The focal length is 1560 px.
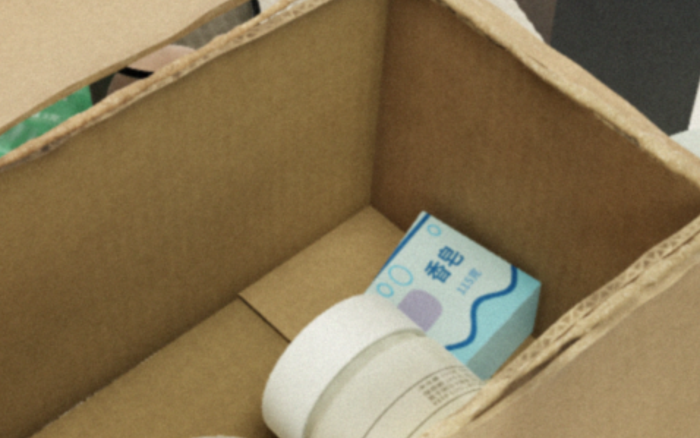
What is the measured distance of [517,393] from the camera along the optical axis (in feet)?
1.71

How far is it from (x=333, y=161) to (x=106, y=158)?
0.488 feet

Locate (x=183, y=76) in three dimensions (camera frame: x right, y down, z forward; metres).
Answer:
(-0.065, -0.056, 0.617)

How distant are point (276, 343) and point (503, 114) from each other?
15.8 centimetres

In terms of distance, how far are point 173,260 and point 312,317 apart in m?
0.08

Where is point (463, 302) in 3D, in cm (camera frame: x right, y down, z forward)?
(5.1, 3.8, 70.1)

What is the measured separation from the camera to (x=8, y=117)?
1.913 ft

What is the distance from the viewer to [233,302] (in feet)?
2.46

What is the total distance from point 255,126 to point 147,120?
0.07m

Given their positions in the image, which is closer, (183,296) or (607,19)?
(183,296)

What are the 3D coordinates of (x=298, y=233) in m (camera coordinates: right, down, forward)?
(-0.025, 0.007, 0.756)

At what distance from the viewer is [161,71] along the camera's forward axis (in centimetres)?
61.3

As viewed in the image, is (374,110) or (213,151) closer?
(213,151)

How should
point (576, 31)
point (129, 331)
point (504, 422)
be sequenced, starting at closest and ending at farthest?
point (504, 422) → point (129, 331) → point (576, 31)

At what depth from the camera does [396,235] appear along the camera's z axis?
775mm

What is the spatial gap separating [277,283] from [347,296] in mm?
35

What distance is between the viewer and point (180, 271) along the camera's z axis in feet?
2.31

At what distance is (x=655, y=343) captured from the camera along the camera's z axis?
22.13 inches

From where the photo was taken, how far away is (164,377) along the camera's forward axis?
71.9cm

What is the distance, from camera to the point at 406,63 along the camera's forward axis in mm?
700

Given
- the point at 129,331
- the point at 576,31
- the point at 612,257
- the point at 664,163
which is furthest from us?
the point at 576,31

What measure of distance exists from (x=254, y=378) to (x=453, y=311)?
0.10m

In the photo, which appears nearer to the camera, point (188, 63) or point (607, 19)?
point (188, 63)
